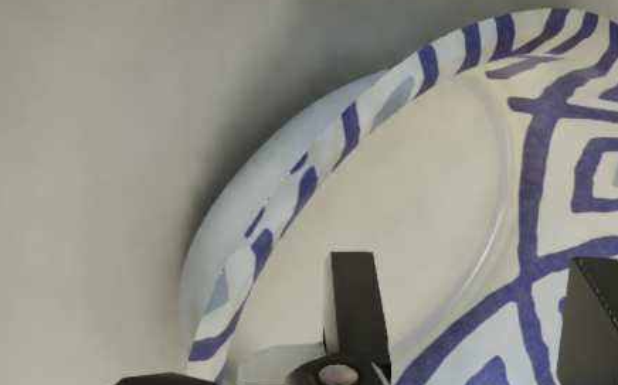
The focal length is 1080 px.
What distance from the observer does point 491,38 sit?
22.0 cm

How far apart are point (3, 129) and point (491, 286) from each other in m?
0.17

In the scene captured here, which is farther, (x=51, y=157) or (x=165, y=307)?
(x=165, y=307)

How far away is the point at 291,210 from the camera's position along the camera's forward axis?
0.691ft

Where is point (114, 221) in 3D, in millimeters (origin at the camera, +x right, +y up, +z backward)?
(-43, -6, -237)

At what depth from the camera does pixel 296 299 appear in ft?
0.93

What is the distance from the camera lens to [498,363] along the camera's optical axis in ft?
1.04

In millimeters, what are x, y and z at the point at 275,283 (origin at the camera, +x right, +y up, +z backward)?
(-9, -23, -276)

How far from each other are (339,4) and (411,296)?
0.10 meters

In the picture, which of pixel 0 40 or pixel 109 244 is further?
pixel 109 244

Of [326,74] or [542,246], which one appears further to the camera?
[542,246]

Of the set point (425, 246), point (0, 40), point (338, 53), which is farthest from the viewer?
point (425, 246)

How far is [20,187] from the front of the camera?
0.22 metres

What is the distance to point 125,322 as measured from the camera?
0.25 m

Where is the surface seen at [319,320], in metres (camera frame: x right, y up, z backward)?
(0.003, -0.035, -0.294)

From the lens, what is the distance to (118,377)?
26.2 cm

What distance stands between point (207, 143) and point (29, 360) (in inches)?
2.51

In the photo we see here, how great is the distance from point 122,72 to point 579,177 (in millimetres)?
139

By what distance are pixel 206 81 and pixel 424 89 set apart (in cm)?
4.8

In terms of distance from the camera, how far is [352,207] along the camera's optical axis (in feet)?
0.91

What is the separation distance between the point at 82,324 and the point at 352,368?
0.14 meters

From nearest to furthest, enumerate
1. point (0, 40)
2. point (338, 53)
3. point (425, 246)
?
point (0, 40), point (338, 53), point (425, 246)

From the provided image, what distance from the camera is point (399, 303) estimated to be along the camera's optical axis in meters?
0.31
